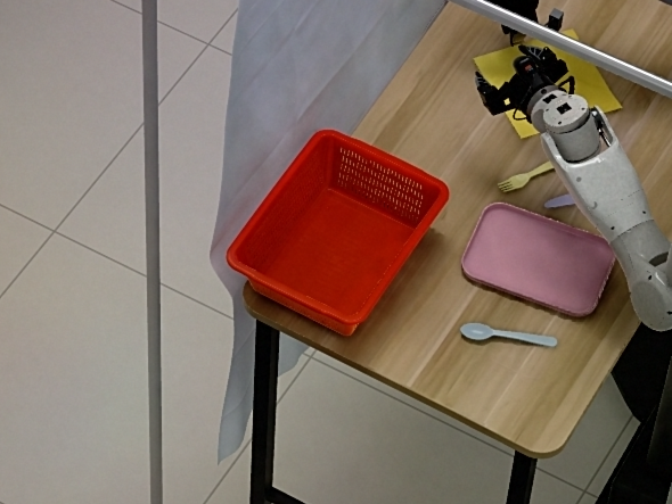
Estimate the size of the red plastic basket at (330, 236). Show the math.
True span ≈ 32.2 cm
Opposite edges: (282, 304), (387, 153)
Span in pixels = sqrt((387 - 282)^2 + (304 - 153)^2) = 184 px
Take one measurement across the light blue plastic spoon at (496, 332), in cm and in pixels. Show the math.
True span ≈ 15.9 cm
Opposite edges: (460, 329), (556, 339)
Span in pixels = sqrt((556 - 460)^2 + (339 - 329)^2) = 97 px
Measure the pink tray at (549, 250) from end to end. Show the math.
True span ≈ 23.9 cm
Opposite edges: (471, 234), (605, 283)
Span in pixels = sqrt((605 - 471)^2 + (283 - 234)^2) = 143 px
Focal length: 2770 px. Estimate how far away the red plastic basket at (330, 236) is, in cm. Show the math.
Distance = focal length * true span / span in pixels = 2770 * 32.2 / 184 = 484.8 cm
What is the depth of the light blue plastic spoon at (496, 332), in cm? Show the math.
Distance = focal length * true span / span in pixels = 2770 * 15.9 / 97 = 454.1 cm
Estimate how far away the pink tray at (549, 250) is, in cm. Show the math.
Distance = focal length * true span / span in pixels = 2770 * 23.9 / 143 = 463.0 cm
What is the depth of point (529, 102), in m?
4.526
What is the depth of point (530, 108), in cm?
452.1
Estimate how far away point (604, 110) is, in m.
4.829
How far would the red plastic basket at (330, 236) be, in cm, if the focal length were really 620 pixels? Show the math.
Distance = focal length * true span / span in pixels = 620 * 32.2 / 184 = 108.5 cm
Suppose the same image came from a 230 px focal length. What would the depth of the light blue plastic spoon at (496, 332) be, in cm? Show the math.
Distance = focal length * true span / span in pixels = 230 * 15.9 / 97 = 37.7 cm
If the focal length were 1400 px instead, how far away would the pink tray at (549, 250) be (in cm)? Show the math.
Distance = focal length * true span / span in pixels = 1400 * 23.9 / 143 = 234.0 cm
